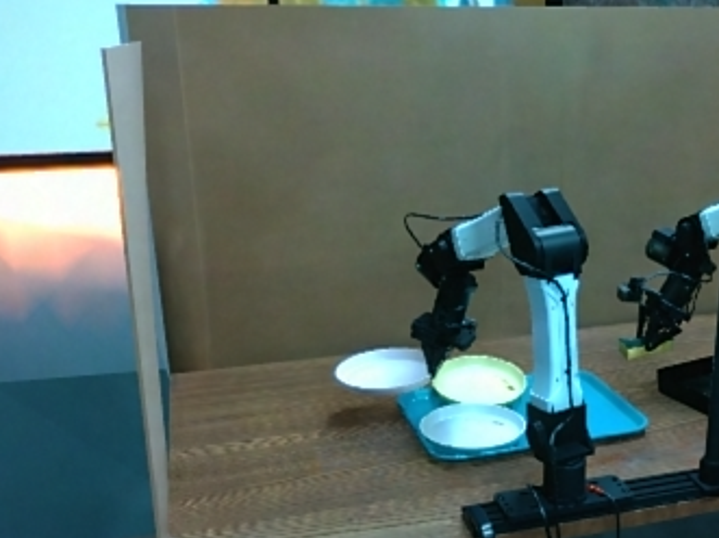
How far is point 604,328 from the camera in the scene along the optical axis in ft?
6.808

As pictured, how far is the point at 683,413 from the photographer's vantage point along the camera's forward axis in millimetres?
1591

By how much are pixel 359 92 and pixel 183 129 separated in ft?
1.196

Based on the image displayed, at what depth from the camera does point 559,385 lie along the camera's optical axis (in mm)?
1231

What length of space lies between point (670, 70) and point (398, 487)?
1182mm

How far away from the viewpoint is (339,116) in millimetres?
1886

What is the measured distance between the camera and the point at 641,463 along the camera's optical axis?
1.415 meters

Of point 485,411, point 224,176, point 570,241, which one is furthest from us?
point 224,176

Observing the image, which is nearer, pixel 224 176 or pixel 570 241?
pixel 570 241

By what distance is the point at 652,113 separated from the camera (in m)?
1.987

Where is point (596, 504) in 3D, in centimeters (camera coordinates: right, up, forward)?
(34.5, -34.4, 125.3)

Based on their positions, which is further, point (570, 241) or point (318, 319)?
point (318, 319)

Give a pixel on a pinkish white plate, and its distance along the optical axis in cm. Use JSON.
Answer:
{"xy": [370, 369], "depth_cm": 165.7}

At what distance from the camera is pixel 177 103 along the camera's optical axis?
1857 millimetres

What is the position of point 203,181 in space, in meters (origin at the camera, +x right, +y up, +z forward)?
(-0.317, 0.181, 1.900)

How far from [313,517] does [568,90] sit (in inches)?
43.93

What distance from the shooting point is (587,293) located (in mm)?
2067

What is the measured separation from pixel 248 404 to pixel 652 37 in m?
1.189
